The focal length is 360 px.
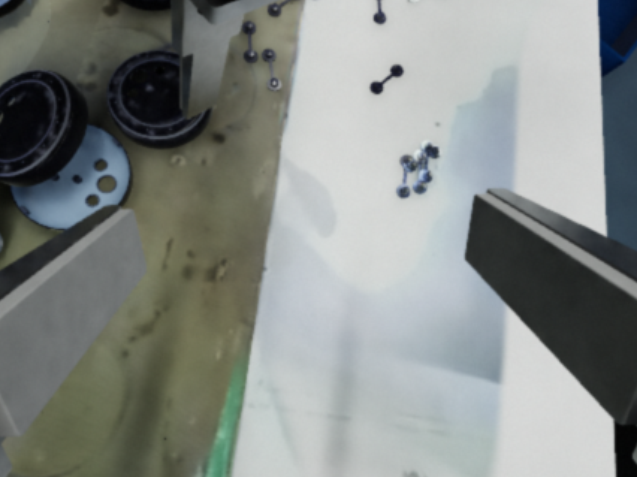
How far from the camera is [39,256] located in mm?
59

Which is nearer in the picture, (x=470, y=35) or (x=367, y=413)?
(x=367, y=413)

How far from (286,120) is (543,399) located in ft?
0.811

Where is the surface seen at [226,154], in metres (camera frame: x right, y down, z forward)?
(-0.061, -0.054, 0.228)

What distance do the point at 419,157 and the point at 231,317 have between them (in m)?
0.166

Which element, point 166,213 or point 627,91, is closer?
point 166,213

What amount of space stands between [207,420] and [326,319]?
0.291 feet

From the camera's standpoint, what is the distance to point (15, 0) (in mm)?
204

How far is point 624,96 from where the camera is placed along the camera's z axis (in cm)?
135.5

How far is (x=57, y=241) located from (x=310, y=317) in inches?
6.85

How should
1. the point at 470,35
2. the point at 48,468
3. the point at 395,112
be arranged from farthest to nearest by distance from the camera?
the point at 470,35
the point at 395,112
the point at 48,468

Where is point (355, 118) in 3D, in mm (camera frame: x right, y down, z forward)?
(24, -86, 260)

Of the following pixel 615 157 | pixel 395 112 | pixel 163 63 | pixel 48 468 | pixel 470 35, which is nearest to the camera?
pixel 48 468

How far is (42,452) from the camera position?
0.584 feet

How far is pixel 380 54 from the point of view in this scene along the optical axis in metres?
0.275

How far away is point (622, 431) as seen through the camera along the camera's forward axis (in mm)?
384

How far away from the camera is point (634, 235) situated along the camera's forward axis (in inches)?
49.08

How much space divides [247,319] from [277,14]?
212mm

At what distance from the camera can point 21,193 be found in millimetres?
194

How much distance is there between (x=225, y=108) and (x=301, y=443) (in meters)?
0.212

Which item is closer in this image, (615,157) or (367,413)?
(367,413)

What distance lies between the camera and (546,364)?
25.4cm

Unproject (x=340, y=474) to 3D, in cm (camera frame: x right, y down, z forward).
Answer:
(1.0, 13.5, 21.4)
